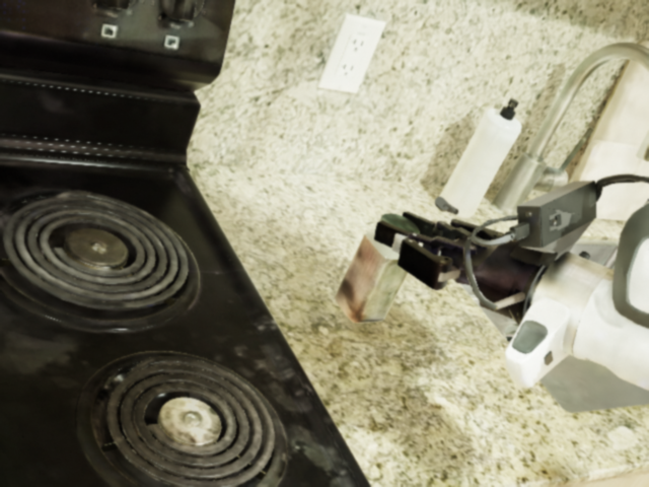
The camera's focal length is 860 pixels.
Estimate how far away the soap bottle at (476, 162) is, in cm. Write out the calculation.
Real span: about 6.1 cm
Endpoints: (462, 154), (495, 173)
Apparent span = sqrt((495 - 462)^2 + (173 - 154)^2) = 38 px
Depth = focal length * real span / apparent span = 860 * 6.1 / 38 = 138.1 cm
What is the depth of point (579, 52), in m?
1.434
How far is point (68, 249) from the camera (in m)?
0.852
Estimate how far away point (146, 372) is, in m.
0.751
